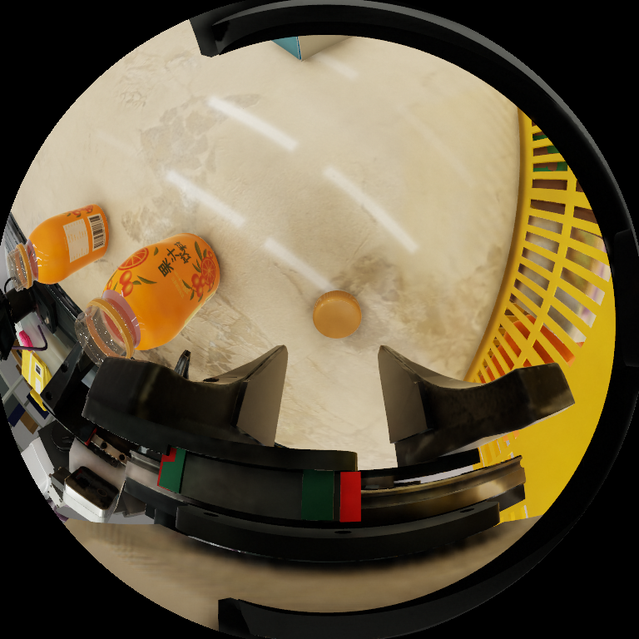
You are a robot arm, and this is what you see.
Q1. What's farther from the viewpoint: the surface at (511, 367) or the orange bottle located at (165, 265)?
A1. the surface at (511, 367)

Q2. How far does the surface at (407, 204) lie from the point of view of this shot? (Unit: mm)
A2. 142 mm

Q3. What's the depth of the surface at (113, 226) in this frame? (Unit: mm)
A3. 150 mm

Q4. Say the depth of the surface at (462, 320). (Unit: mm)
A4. 190 mm

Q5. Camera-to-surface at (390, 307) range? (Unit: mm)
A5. 187 mm

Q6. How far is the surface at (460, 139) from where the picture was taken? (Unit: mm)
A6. 109 mm

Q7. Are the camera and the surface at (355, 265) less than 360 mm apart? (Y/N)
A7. Y

